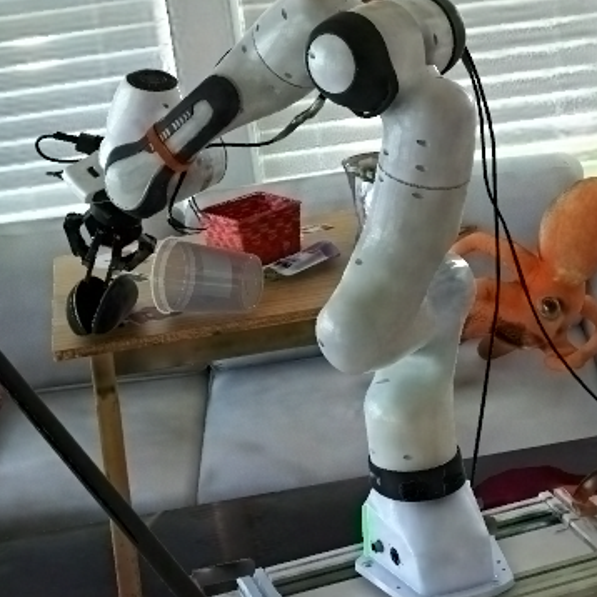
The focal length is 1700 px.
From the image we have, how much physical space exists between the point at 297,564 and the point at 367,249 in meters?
0.463

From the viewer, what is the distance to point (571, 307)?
3.488 metres

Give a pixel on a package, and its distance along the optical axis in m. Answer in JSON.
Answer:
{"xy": [326, 250], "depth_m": 2.684}

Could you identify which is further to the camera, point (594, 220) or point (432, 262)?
point (594, 220)

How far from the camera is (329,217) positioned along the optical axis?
2.953 metres

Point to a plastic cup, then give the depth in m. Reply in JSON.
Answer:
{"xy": [192, 267], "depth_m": 2.487}

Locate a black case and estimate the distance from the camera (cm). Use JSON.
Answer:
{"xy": [100, 304], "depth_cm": 247.9}

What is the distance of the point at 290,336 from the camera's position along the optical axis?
2538 mm

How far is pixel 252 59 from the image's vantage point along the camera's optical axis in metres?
2.050

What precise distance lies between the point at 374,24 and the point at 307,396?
6.018ft

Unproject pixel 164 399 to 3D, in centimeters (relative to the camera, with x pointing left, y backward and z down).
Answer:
(29.7, -374.2, 22.3)

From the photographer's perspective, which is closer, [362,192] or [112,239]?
[112,239]

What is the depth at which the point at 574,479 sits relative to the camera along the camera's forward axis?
3.044 m

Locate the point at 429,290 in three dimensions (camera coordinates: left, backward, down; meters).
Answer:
(-0.159, -2.056, -0.009)

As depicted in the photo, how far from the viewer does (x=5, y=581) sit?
2.979 metres

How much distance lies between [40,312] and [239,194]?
0.520 meters

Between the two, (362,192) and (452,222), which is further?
(362,192)

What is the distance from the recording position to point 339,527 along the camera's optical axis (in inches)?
118.42

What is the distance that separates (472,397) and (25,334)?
3.349 feet

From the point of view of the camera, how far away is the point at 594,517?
222.8 cm
